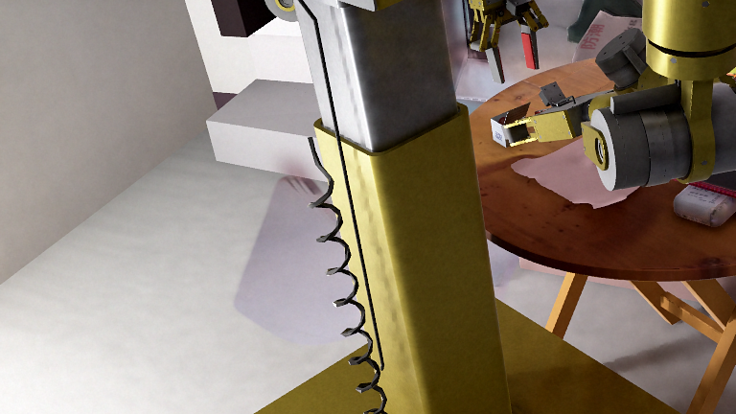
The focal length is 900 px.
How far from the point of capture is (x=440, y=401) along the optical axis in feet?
3.909

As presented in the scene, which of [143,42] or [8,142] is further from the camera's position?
[143,42]

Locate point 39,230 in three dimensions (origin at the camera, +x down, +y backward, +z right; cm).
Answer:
(6.7, -255.0, -93.2)

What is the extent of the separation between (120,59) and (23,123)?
1.264 feet

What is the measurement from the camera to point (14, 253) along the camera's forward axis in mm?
2490

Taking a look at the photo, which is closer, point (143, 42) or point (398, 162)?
point (398, 162)

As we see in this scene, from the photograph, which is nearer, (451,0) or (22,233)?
(451,0)

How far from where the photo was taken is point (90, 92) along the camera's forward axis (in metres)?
2.632

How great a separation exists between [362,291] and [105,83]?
68.63 inches

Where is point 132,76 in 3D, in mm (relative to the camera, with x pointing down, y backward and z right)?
(-402, -2759, -723)

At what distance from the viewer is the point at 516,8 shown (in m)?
1.280

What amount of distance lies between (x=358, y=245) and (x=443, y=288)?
12.4 centimetres

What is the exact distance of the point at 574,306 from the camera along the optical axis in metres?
1.704

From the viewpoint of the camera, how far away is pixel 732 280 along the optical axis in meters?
1.811

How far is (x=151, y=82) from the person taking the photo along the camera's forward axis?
9.284 feet

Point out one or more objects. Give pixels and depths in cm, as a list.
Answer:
- white rounded block [700, 211]: 117.6 cm

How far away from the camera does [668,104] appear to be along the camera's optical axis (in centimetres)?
77.2

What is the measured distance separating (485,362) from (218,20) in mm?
1905
